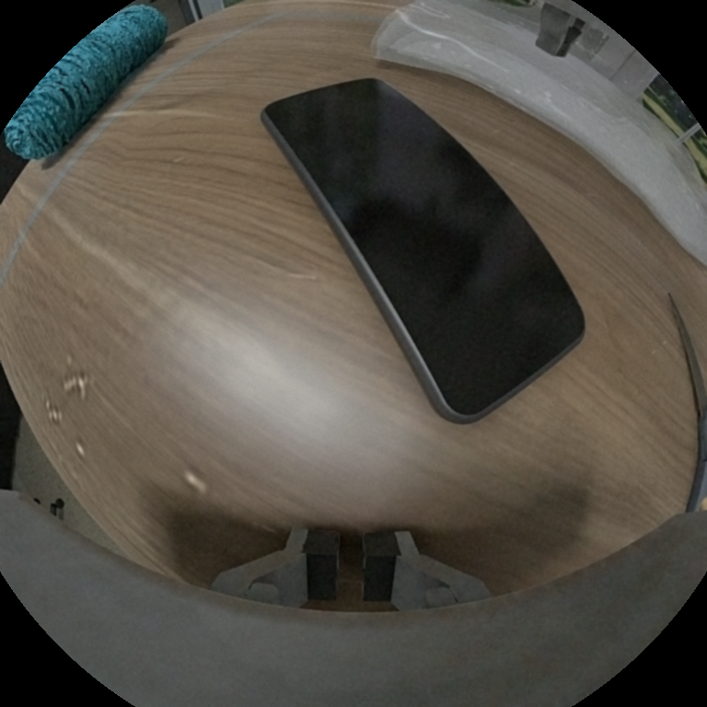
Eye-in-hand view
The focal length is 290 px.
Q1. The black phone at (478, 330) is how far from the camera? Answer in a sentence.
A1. Relative to the camera, the black phone at (478, 330) sits at a depth of 8.4 centimetres.

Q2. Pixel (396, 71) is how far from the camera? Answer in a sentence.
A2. Relative to the camera, pixel (396, 71) sits at a depth of 12.5 centimetres.

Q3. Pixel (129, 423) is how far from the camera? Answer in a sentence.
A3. Relative to the camera, pixel (129, 423) sits at a depth of 8.7 centimetres.

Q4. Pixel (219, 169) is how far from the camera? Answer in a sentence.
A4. Relative to the camera, pixel (219, 169) sits at a depth of 10.7 centimetres.

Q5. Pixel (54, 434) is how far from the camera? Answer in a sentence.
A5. Relative to the camera, pixel (54, 434) sits at a depth of 8.5 centimetres.

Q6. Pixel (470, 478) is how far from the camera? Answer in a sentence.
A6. Relative to the camera, pixel (470, 478) sits at a depth of 8.6 centimetres.

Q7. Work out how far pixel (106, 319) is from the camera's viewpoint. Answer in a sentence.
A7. The z-distance from the camera to pixel (106, 319) is 9.4 centimetres.

